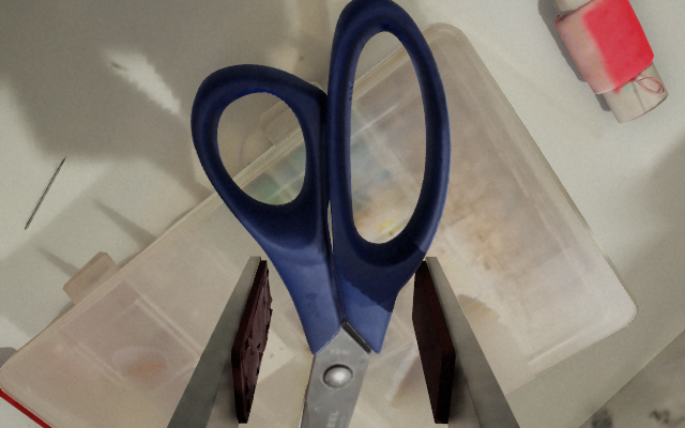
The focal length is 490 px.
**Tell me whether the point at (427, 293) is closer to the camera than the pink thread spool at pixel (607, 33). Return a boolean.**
True

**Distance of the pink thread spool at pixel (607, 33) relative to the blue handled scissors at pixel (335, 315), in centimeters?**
12

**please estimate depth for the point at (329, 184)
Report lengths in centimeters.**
13

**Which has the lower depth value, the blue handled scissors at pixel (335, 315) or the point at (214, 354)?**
point at (214, 354)

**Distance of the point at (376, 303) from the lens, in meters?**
0.14

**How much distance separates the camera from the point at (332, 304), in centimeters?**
14

